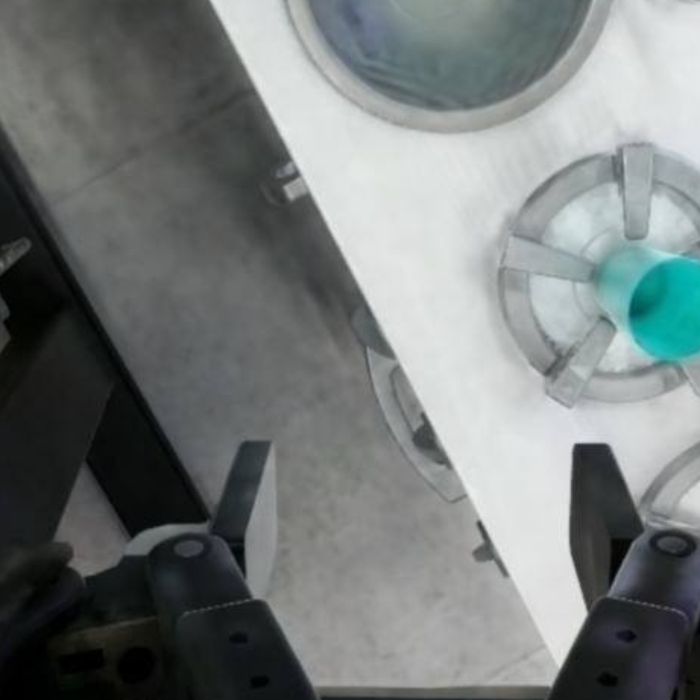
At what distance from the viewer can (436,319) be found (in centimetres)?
59.7

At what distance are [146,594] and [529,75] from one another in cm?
46.6

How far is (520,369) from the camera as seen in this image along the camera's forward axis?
0.608 metres

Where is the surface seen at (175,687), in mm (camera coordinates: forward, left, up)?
(153, 22, -43)

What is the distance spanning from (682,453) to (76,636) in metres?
0.515

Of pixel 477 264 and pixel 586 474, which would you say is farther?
pixel 477 264

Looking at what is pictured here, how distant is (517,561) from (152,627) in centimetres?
49.1

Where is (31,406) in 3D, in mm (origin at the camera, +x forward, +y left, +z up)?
(765, 206, -36)

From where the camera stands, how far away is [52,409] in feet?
2.636

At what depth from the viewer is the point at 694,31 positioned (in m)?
0.573

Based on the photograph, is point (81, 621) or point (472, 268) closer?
point (81, 621)

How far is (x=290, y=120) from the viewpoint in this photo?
1.854 ft

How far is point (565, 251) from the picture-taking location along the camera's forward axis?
1.881 ft

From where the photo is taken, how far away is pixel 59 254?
39.04 inches

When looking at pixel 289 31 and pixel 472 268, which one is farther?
pixel 472 268

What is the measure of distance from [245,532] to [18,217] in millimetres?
842

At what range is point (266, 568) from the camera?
0.664ft
